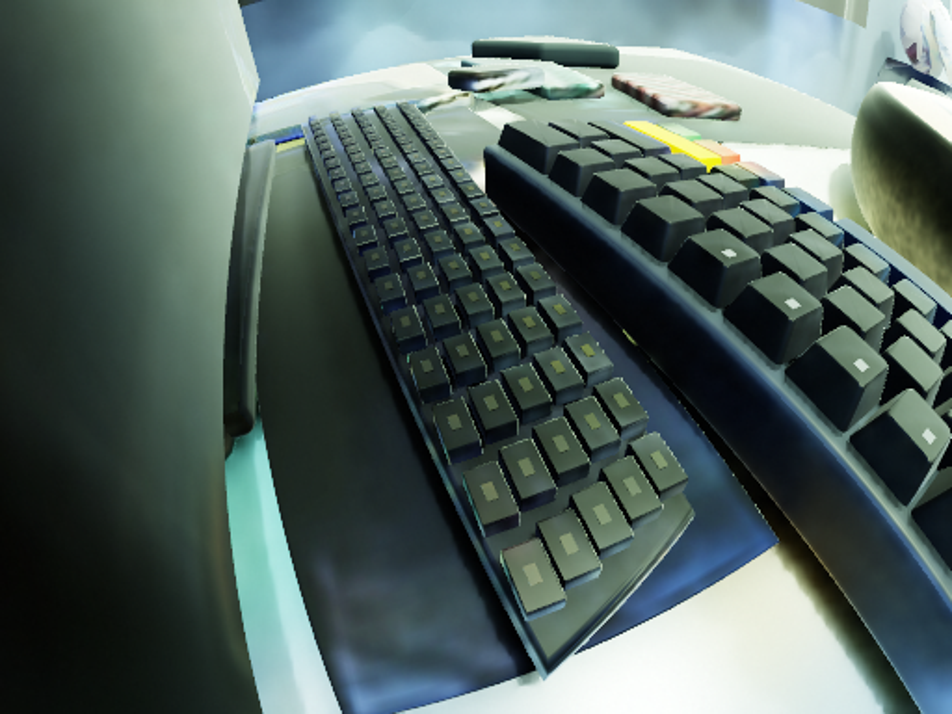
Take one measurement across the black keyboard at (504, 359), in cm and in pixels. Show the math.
Physical size ≈ 4.0 cm
Endpoints: (411, 407), (581, 321)
Size in the image = sqrt((581 - 411)^2 + (407 - 321)^2) = 191 px
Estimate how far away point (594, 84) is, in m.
0.304
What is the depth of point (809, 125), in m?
0.289
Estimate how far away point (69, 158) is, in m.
0.038
